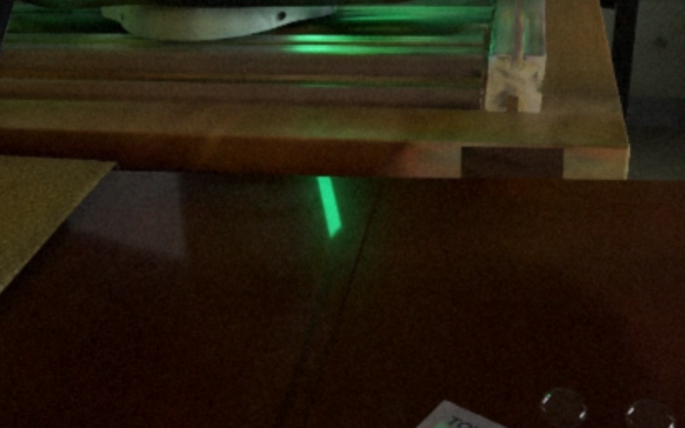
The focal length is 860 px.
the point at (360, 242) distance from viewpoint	18.2 inches
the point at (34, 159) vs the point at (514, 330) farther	the point at (34, 159)
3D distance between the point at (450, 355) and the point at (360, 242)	4.1 inches
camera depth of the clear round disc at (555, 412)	13.2 inches
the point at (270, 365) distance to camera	15.0 inches
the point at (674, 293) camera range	15.8 inches
